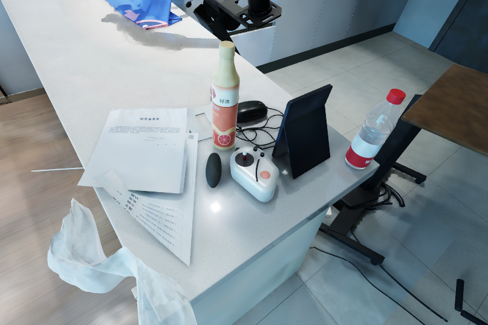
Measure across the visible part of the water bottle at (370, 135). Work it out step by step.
Real span ~ 17.5 cm
Opposite edges: (350, 166), (392, 103)
Span in the image = sqrt((392 - 350)**2 + (166 - 103)**2) = 76 px
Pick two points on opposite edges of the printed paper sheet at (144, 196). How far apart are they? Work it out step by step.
Real span ~ 15.6 cm
Opposite edges: (109, 194), (194, 199)
Span in the image = sqrt((194 - 109)**2 + (199 - 194)**2) = 85 px
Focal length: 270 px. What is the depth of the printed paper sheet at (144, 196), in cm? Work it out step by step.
Depth = focal length * real span / span in the image = 270 * 15.6 / 85 = 49.6 cm
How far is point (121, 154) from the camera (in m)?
0.60
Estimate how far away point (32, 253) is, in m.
1.26
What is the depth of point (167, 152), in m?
0.62
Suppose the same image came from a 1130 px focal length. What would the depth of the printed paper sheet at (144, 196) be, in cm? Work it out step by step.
Depth = focal length * real span / span in the image = 1130 * 15.6 / 85 = 207.4 cm
